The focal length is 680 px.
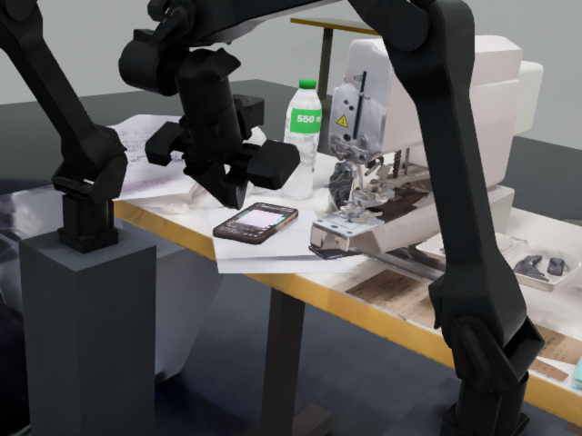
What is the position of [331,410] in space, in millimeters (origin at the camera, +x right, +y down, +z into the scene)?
(113, 536, 1893)

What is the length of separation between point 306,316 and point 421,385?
509 mm

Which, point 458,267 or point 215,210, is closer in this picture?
point 458,267

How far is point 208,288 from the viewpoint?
5.992 feet

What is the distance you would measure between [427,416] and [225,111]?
0.38 meters

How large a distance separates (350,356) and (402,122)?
58.63 inches

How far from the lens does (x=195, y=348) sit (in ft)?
7.00

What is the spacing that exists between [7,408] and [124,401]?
0.68 meters

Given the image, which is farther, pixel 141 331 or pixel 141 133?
pixel 141 133

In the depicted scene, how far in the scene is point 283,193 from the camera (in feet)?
4.12

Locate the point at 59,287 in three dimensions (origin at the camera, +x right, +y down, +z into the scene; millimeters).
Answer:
(-322, 97, 945)

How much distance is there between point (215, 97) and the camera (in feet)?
2.39

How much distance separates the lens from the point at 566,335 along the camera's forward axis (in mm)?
842

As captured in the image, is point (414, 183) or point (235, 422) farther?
point (235, 422)

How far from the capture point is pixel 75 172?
0.97 metres

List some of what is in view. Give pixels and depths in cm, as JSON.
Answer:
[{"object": "white paper sheet", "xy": [279, 244], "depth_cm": 102.1}, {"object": "black smartphone", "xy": [250, 231], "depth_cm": 104.5}, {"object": "brown paper sheet", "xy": [407, 305], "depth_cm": 88.5}]

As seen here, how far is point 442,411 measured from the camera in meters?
0.68

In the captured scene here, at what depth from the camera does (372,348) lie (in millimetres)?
2225
